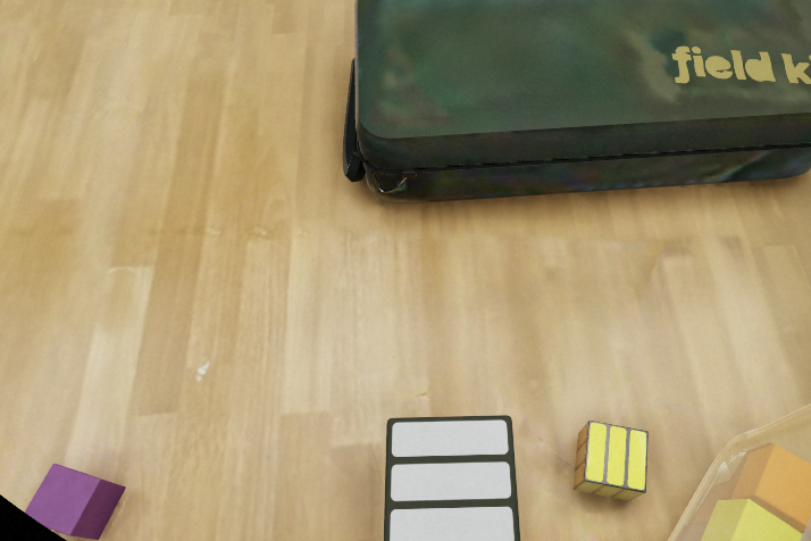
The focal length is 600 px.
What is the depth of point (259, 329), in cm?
34.4
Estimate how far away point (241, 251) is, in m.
0.368
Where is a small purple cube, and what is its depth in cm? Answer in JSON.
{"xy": [61, 498], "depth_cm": 27.6}
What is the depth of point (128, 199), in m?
0.386
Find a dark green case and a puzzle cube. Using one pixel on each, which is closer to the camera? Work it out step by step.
Dark green case: at (440, 41), depth ≈ 35.5 cm
Puzzle cube: at (470, 504), depth ≈ 24.8 cm
Compare the depths: 24.8 < 35.5
Closer: puzzle cube
